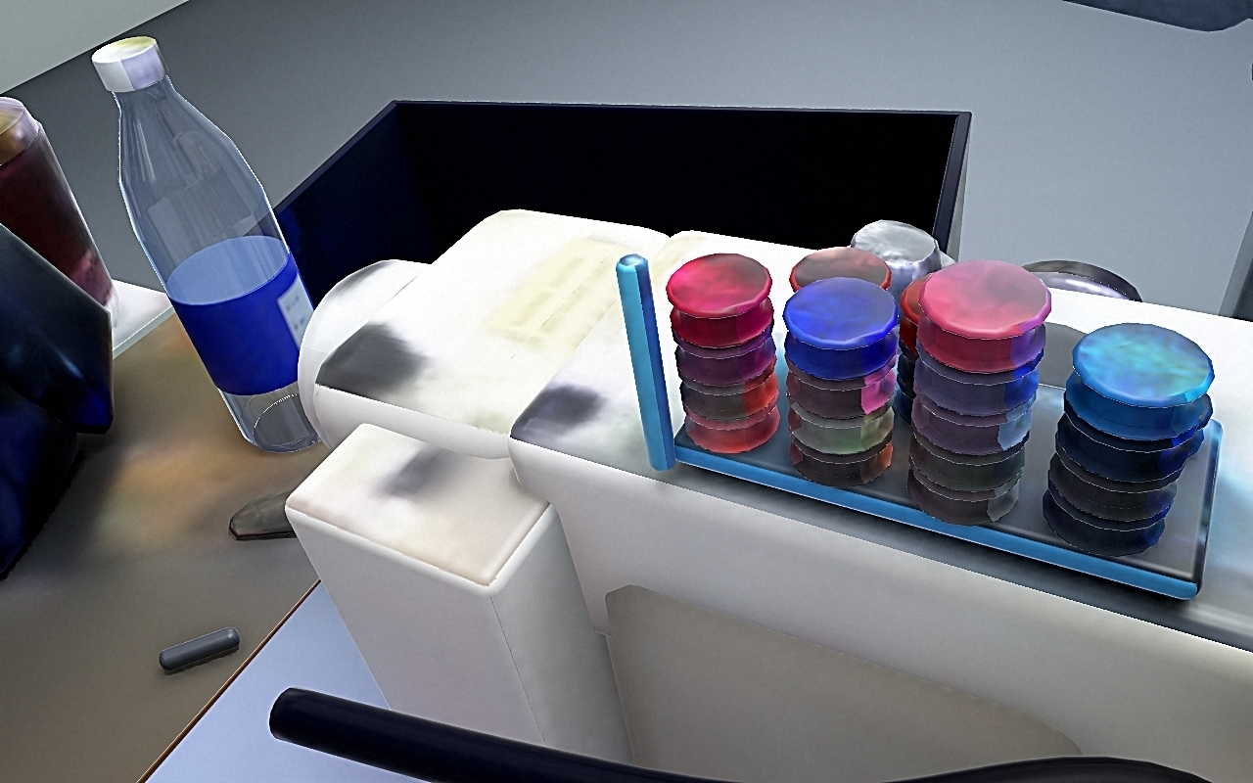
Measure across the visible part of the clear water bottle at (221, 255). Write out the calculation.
True span ≈ 20.9 cm
Opposite edges: (138, 90), (315, 443)
Span in the image = √((315 - 138)² + (443 - 90)²) = 395 px
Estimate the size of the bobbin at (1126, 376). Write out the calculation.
True span ≈ 2.1 cm
Opposite edges: (1073, 359), (1203, 402)
Span in the image = √((1203 - 1073)² + (402 - 359)²) = 137 px
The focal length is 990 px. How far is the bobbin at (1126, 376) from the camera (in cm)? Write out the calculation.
Depth = focal length · true span / span in the image = 990 · 2.1 / 137 = 15.2 cm
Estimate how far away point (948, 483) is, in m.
0.171
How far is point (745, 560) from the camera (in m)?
0.210
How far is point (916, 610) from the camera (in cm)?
19.4
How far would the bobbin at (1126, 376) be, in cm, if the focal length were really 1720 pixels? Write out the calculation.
Depth = focal length · true span / span in the image = 1720 · 2.1 / 137 = 26.4 cm
